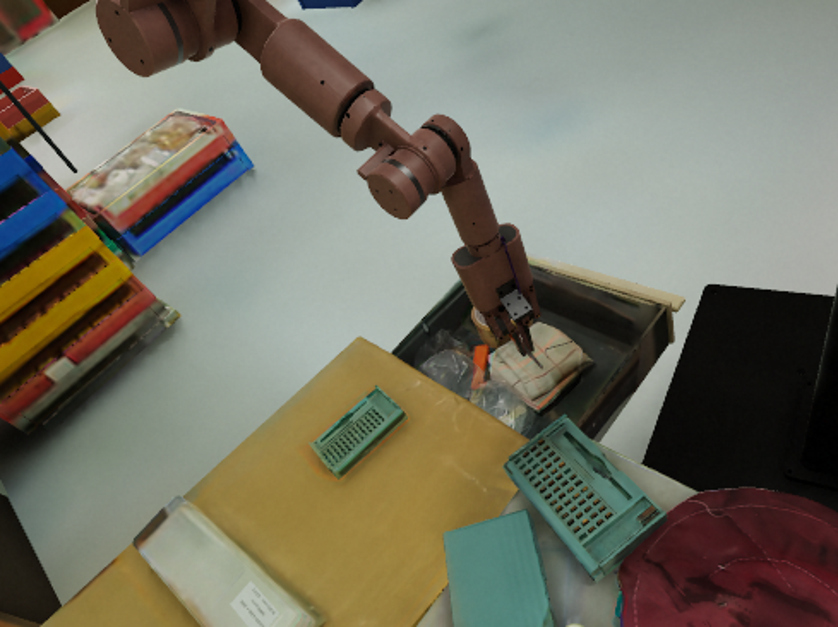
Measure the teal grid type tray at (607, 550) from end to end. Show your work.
Actual size ~ 12.1 cm
Edges: (536, 435), (632, 549)
Size in pixels = sqrt((632 - 536)**2 + (549 - 435)**2) = 149 px
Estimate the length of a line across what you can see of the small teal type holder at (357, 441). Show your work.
Actual size ~ 12.0 cm
Edges: (322, 462), (393, 400)
Size in pixels = sqrt((393 - 322)**2 + (462 - 400)**2) = 94 px
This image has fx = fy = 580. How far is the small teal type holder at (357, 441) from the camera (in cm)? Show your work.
Distance = focal length * actual size / size in pixels = 580 * 12.0 / 94 = 74.0 cm
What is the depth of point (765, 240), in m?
1.56
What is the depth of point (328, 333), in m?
1.93
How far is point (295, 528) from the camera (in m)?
0.71
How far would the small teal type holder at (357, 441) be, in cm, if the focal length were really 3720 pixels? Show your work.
Distance = focal length * actual size / size in pixels = 3720 * 12.0 / 94 = 474.9 cm
